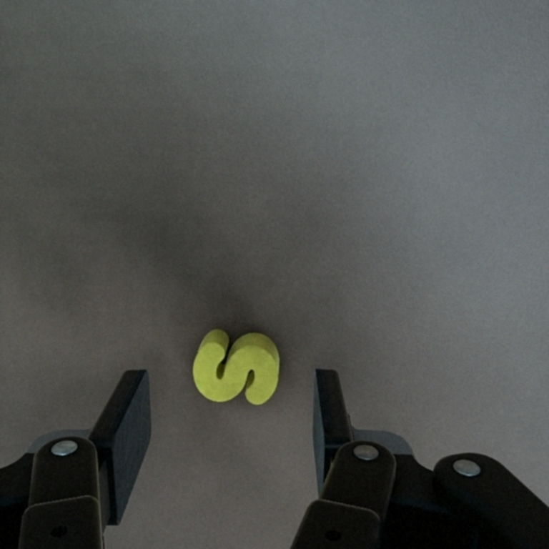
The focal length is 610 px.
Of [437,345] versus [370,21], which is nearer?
[370,21]

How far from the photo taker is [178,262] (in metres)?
0.18

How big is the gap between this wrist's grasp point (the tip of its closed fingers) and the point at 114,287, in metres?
0.05

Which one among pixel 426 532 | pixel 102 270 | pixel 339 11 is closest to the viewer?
pixel 426 532

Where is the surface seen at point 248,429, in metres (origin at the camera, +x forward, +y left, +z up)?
(0.202, 0.009, -0.051)

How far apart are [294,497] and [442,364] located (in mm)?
69

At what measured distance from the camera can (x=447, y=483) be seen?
0.365 ft

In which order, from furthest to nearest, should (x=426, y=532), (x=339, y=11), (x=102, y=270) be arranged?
(x=102, y=270) > (x=339, y=11) > (x=426, y=532)

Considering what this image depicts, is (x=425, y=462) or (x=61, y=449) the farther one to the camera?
(x=425, y=462)

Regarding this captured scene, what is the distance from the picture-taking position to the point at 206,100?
0.17m

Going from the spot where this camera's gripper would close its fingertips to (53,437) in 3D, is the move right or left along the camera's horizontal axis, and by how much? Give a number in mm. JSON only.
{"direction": "left", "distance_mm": 37}

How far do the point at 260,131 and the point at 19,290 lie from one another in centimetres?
8.8

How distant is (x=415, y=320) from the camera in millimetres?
190

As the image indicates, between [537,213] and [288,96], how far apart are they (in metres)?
0.08

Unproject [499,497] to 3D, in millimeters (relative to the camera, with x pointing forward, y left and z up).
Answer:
(106, -39, -39)

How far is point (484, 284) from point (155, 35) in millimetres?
120

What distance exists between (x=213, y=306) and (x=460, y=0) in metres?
0.11

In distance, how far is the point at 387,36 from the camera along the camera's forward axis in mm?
166

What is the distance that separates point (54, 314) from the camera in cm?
19.0

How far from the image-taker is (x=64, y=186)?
17.9cm

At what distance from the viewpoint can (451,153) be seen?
175 millimetres

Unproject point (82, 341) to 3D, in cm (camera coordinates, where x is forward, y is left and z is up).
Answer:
(19.3, 6.1, -2.1)

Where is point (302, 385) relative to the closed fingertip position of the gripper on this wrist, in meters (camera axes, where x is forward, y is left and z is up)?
(0.027, -0.021, -0.001)

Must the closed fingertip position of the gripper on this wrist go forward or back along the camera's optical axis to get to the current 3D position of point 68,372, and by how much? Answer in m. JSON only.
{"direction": "forward", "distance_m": 0.026}

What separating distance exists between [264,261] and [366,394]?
0.181ft

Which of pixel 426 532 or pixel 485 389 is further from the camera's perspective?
pixel 485 389

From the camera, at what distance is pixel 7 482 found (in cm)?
11.9
